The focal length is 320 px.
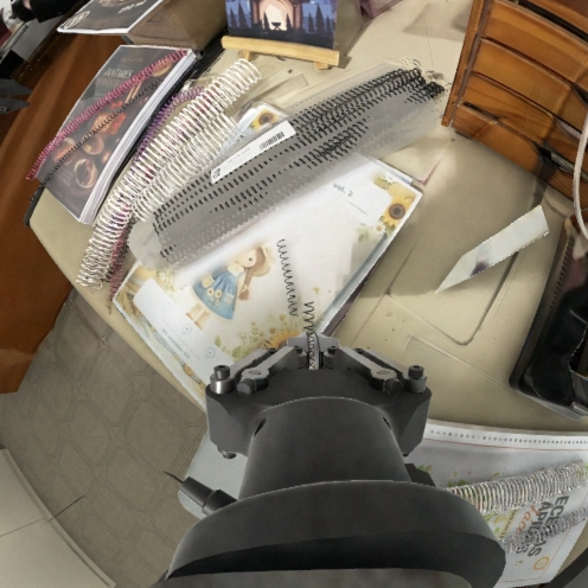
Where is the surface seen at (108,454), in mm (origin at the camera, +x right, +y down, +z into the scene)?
(-866, 766, 1181)

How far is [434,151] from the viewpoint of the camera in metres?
0.291

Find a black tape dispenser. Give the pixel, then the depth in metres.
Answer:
(570,383), 0.184 metres

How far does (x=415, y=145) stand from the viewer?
0.297 m

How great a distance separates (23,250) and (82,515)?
4.767 feet

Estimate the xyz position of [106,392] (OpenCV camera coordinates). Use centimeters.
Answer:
(-84.1, 45.6, 120.5)

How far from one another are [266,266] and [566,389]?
29.5 centimetres

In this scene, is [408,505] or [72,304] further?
[72,304]

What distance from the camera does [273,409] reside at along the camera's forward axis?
97 mm

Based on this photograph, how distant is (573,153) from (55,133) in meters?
1.421

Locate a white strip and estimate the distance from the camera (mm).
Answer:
(532, 229), 223 mm

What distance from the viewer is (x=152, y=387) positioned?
1150 millimetres

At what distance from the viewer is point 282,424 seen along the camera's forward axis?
83mm

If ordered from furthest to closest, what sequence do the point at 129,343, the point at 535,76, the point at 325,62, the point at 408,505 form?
the point at 129,343
the point at 325,62
the point at 535,76
the point at 408,505

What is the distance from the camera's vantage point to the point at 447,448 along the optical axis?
0.245 meters

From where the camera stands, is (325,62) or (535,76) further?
(325,62)

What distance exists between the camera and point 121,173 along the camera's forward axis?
38.0 centimetres

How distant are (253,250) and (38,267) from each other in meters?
1.345

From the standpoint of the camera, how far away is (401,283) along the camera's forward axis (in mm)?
289
